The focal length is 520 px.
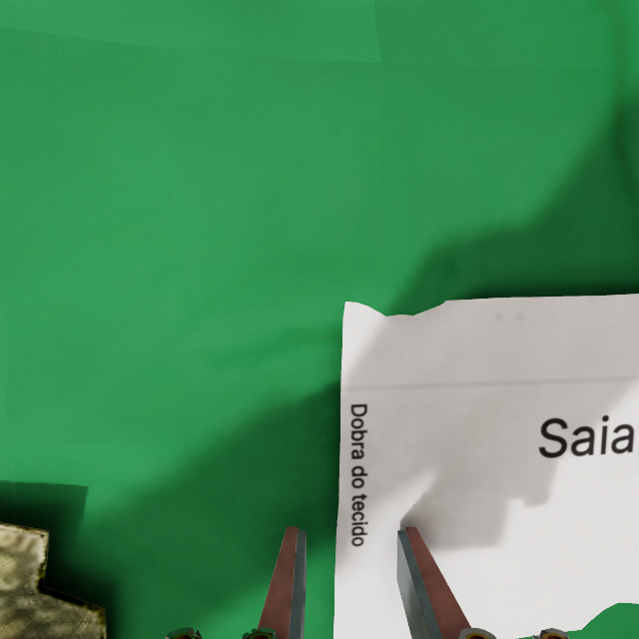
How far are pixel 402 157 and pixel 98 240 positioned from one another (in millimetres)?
116

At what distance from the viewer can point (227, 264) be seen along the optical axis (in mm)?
190

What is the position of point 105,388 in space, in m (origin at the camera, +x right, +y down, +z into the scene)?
(-0.077, 0.025, 0.188)

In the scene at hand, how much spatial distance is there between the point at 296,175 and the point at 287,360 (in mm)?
69

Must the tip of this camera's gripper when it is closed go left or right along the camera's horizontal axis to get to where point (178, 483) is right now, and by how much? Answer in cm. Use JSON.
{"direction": "left", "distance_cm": 6.6}

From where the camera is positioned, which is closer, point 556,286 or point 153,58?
point 153,58

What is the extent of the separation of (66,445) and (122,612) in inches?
2.80

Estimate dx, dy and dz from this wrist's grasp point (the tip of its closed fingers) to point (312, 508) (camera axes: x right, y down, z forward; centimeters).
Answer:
(-1.5, -1.0, 2.1)

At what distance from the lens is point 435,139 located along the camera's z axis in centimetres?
19.6

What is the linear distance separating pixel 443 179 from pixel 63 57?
13.9 centimetres

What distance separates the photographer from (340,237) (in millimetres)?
191

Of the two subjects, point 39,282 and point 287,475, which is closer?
point 39,282

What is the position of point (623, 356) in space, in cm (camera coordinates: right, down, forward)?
(11.3, 1.4, 19.4)

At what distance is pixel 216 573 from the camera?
0.686ft

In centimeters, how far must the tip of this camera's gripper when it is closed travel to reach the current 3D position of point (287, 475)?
3.9

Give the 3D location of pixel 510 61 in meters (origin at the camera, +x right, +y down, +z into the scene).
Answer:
(0.072, -0.097, 0.197)

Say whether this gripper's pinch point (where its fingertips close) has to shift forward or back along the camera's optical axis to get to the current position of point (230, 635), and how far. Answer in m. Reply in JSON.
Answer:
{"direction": "forward", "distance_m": 0.023}

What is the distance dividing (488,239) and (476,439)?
2.91 inches

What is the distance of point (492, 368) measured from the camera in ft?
0.623

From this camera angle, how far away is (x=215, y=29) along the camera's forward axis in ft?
0.606

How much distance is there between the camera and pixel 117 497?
0.658ft

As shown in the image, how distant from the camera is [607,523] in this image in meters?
0.207

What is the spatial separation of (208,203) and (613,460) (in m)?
0.181

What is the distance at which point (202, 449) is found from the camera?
0.201 m
